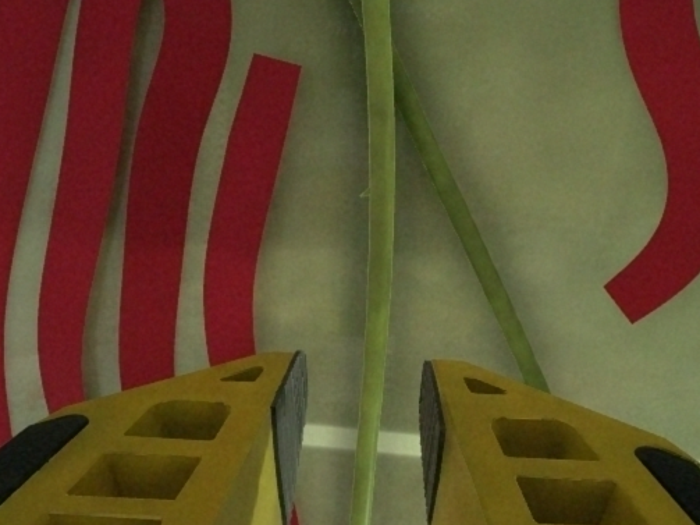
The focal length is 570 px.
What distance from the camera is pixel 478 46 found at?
10.6 centimetres

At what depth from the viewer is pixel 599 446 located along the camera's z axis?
0.215 feet

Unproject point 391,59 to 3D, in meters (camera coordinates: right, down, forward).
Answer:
(0.007, -0.036, 0.100)

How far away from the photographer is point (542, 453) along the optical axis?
0.076m

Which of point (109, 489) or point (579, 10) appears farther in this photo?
point (579, 10)

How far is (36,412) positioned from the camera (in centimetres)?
13.9

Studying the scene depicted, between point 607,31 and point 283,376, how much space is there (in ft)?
0.279

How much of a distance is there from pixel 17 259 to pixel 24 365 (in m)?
0.026

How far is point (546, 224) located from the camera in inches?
4.58

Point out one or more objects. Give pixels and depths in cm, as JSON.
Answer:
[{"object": "rose", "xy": [383, 130], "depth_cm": 10.2}, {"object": "red ribbon", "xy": [153, 236], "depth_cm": 12.1}]

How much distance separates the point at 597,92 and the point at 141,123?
0.288 feet

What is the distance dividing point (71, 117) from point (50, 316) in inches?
1.75

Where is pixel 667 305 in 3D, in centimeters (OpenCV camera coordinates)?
(6.8, 0.9, 12.0)

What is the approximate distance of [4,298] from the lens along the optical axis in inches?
5.08

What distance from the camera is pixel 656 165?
0.111 meters

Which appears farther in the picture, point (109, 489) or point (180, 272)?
point (180, 272)

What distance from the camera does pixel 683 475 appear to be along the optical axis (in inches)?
2.33
